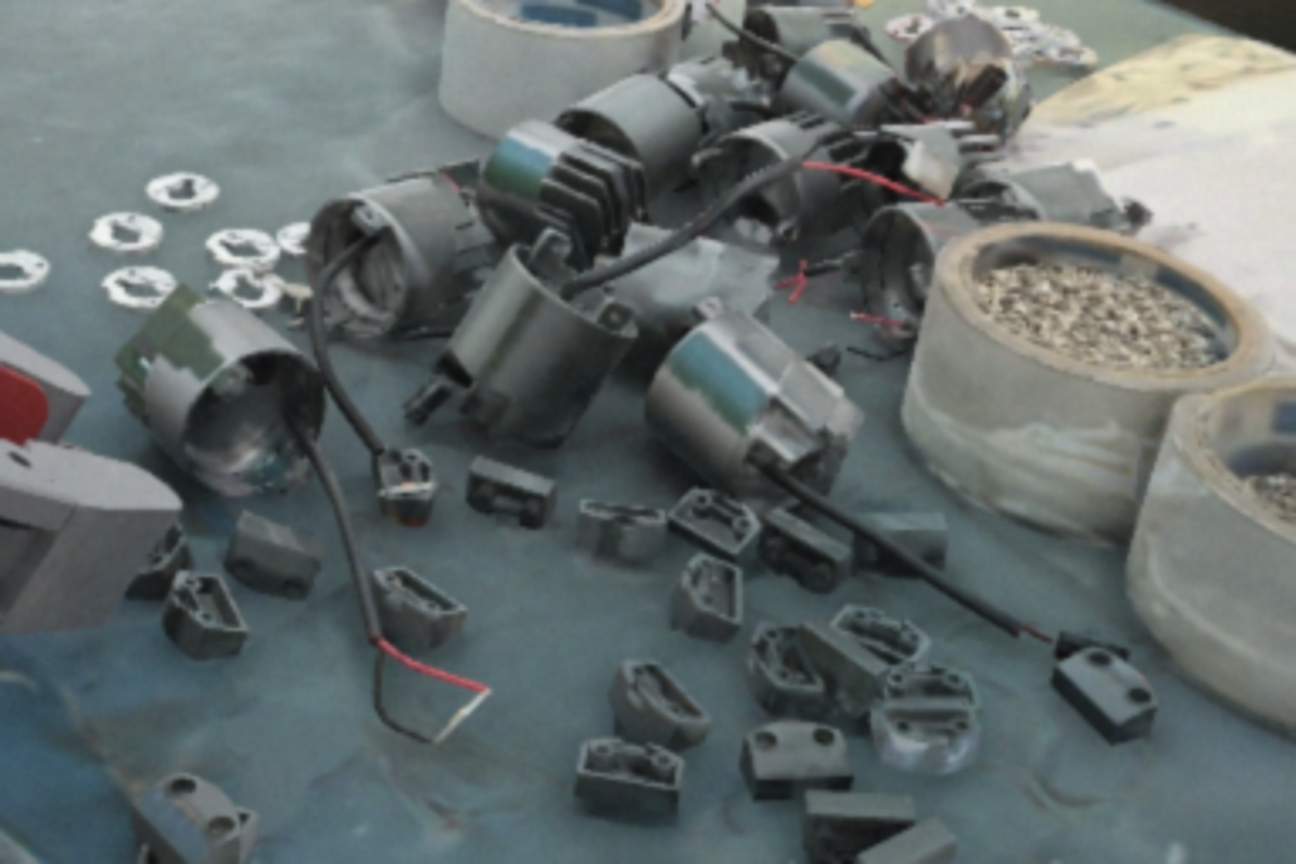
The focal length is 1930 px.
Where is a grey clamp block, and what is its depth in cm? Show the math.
Position in the image: (646, 696)
Endpoints: (617, 671), (691, 745)
Size in the image = √((691 - 617)² + (745 - 671)²) = 105 px
Real size ≈ 2.4 cm
Distance = focal length × real size / size in the image = 1930 × 2.4 / 105 = 44.1 cm
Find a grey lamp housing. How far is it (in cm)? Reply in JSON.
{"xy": [264, 420], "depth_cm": 54.0}
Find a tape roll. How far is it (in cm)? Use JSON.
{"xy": [1041, 457], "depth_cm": 53.7}
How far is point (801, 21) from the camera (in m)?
0.77
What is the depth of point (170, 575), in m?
0.48
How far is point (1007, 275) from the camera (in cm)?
58.9
